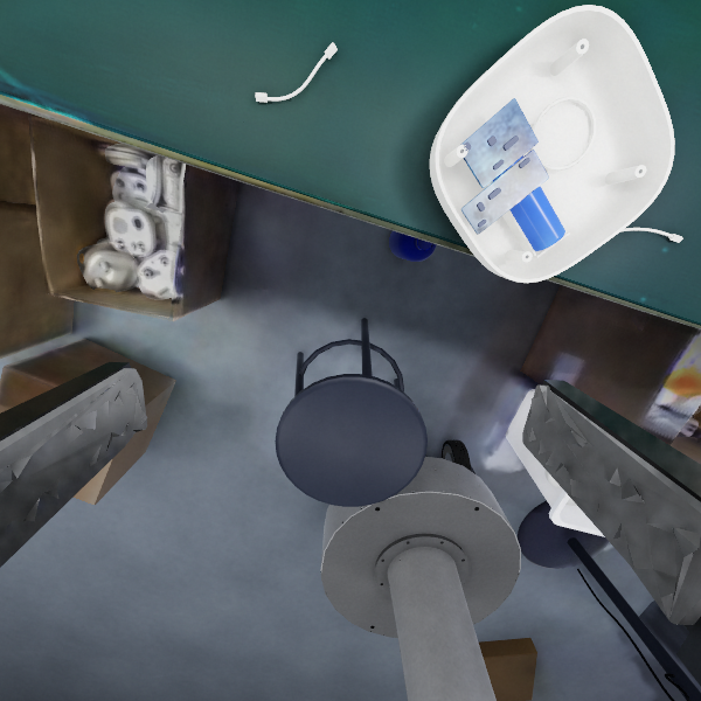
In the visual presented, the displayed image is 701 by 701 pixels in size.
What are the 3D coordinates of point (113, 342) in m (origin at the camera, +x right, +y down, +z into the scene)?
(-0.731, -0.022, 1.014)

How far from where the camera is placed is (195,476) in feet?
3.846

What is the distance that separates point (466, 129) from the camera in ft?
0.622

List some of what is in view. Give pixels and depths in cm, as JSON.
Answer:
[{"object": "stool", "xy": [327, 431], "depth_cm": 62.8}]

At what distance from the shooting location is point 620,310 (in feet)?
2.465

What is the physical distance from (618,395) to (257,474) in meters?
1.078

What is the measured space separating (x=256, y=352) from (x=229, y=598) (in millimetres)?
1120

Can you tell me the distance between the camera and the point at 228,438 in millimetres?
1126

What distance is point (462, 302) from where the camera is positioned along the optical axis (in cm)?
99.0

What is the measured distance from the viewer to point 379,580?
2.863ft

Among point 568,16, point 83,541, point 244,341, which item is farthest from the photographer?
point 83,541

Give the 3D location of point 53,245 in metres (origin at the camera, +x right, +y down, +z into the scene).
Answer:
(-0.616, -0.215, 0.684)

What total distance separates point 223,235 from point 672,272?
885mm

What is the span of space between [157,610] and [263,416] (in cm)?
108.2

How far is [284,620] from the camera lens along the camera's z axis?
1.416 meters

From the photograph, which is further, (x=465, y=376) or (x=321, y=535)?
(x=321, y=535)

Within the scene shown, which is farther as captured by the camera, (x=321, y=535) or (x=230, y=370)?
(x=321, y=535)

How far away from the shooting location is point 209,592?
1357 mm
